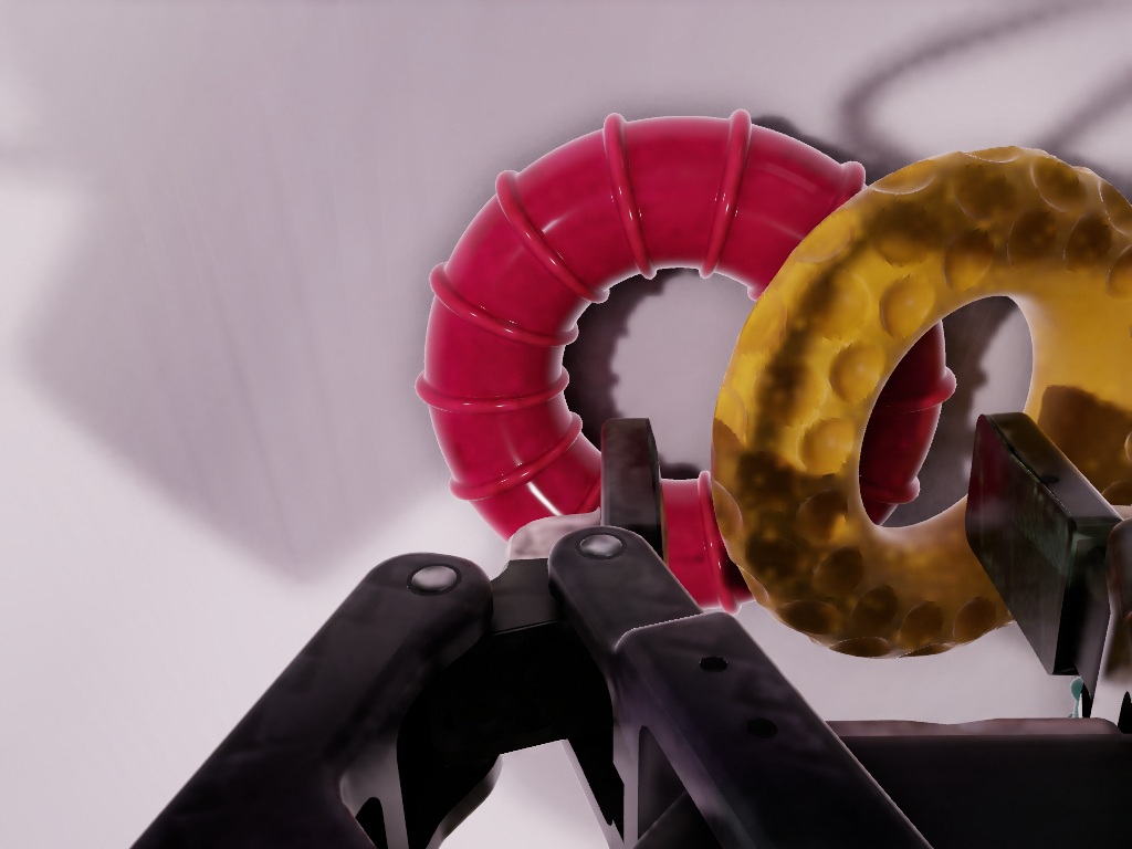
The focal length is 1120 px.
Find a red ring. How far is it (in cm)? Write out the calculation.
Pixel: (500, 336)
Edges: (447, 465), (741, 109)
Size in pixels = sqrt((741 - 447)^2 + (465 - 109)^2) = 462 px
Real size ≈ 8.0 cm
Distance from the camera = focal length * real size / size in pixels = 1120 * 8.0 / 462 = 19.4 cm
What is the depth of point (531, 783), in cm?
26.3
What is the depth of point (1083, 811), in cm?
8.9
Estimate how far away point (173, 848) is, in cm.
8.4
